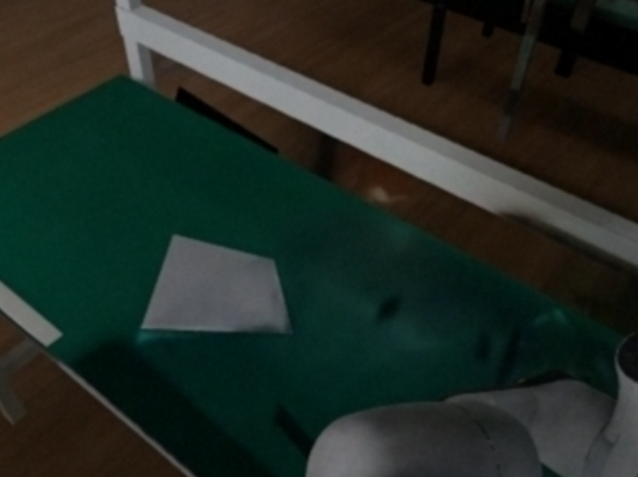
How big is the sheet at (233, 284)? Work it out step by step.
Physical size ~ 19.4 cm
Edge pixels: (157, 282), (281, 286)
Apparent size = sqrt((281 - 157)**2 + (286 - 282)**2) = 124 px
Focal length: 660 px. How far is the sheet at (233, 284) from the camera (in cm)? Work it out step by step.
Depth = focal length * physical size / apparent size = 660 * 19.4 / 124 = 103.3 cm
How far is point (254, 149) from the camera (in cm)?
126.9
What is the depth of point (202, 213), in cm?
114.0
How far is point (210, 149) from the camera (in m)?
1.265
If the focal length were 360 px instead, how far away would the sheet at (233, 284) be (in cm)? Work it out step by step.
Depth = focal length * physical size / apparent size = 360 * 19.4 / 124 = 56.3 cm
